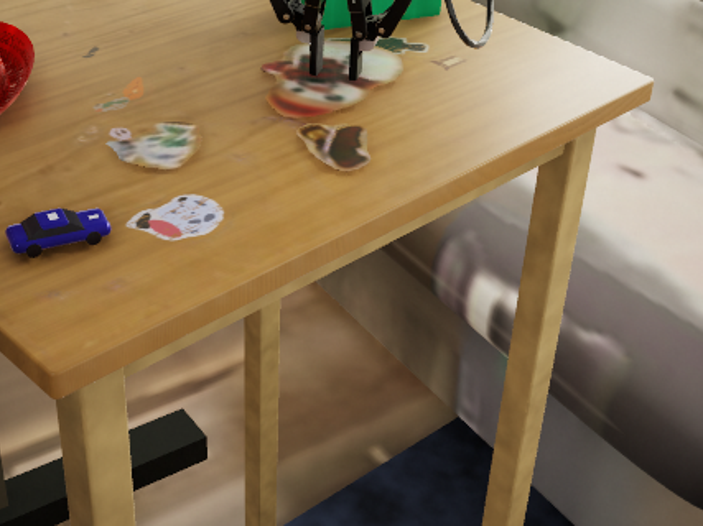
Which is farther from the spot the photo was taken from, the spot at pixel <68, 201> or the spot at pixel <619, 92>? -> the spot at pixel <619, 92>
Check if the small white cutout at <173, 143> is closer to camera than the spot at pixel <654, 403>. (Y/N) -> Y
between the spot at pixel <307, 469> and the small dark cutout at <320, 140> which is further from camera -> the spot at pixel <307, 469>
depth from camera for the spot at pixel <102, 263>
Write numbers in words. -> seven hundred eighty-seven millimetres
